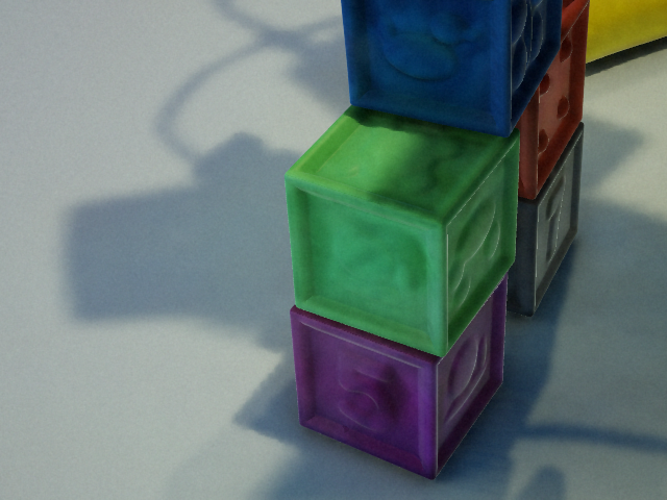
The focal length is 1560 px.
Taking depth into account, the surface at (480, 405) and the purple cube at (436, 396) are 2 inches apart.
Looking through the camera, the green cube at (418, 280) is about 19 inches away.
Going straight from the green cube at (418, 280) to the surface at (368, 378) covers 2 inches.
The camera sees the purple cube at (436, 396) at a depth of 19 inches.
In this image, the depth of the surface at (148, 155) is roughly 26 inches.
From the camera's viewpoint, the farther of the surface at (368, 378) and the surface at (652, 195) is the surface at (652, 195).
